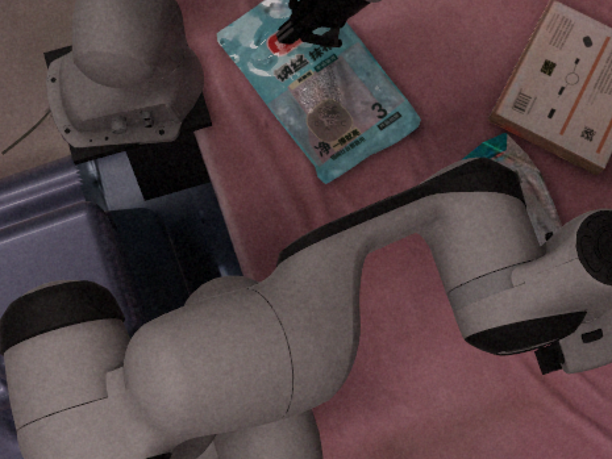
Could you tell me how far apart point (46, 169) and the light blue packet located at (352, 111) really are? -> around 61 cm
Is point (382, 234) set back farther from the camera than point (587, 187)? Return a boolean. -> false
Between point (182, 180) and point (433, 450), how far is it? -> around 65 cm
